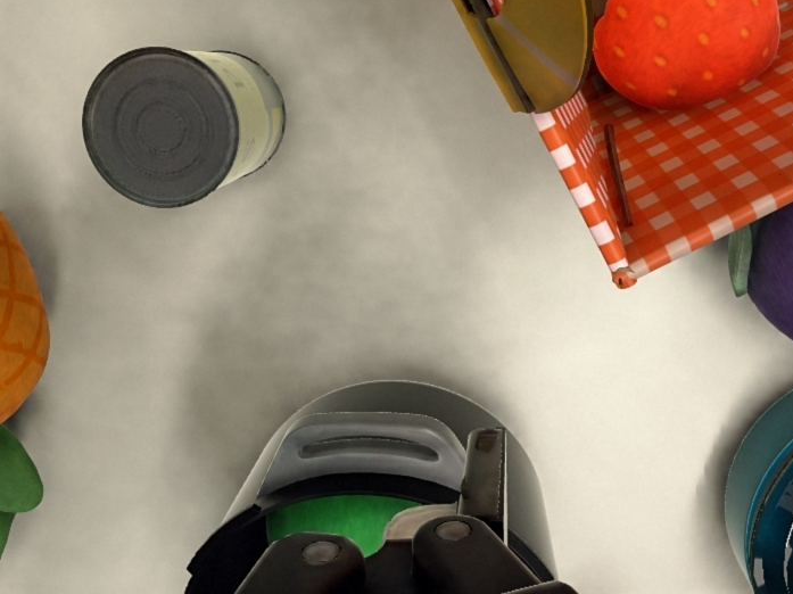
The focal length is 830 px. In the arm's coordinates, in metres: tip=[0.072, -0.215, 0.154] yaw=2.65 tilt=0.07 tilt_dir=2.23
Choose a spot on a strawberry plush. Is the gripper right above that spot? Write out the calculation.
Strawberry plush: at (659, 35)
Where the gripper would land: (570, 287)
Error right in the picture ~ 0.016 m
Error up in the picture ~ 0.085 m
Picture right, in the arm's axes = (cos(yaw), sin(yaw)) = (cos(2.65), sin(2.65)) = (-0.882, 0.472)
Picture up, in the arm's axes = (-sin(yaw), cos(yaw)) = (-0.472, -0.882)
Move = error right * picture right + error up * picture up = 0.016 * (-0.882, 0.472) + 0.085 * (-0.472, -0.882) = (-0.054, -0.067) m
Goal = tip + move = (0.072, -0.215) + (-0.054, -0.067) = (0.018, -0.282) m
Length of the move = sqrt((-0.054)**2 + (-0.067)**2) = 0.086 m
Lined up (within 0.02 m)? 0.086 >= 0.02, so no
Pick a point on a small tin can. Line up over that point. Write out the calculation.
Small tin can: at (135, 107)
Where the gripper would land: (570, 287)
Error right in the picture ~ -0.127 m
Error up in the picture ~ 0.070 m
Picture right, in the arm's axes = (cos(yaw), sin(yaw)) = (cos(2.65), sin(2.65)) = (-0.882, 0.472)
Picture up, in the arm's axes = (-sin(yaw), cos(yaw)) = (-0.472, -0.882)
Move = error right * picture right + error up * picture up = -0.127 * (-0.882, 0.472) + 0.070 * (-0.472, -0.882) = (0.079, -0.122) m
Goal = tip + move = (0.072, -0.215) + (0.079, -0.122) = (0.151, -0.337) m
Length of the move = sqrt(0.079**2 + (-0.122)**2) = 0.145 m
Lined up before the move (within 0.02 m)? 0.145 >= 0.02, so no
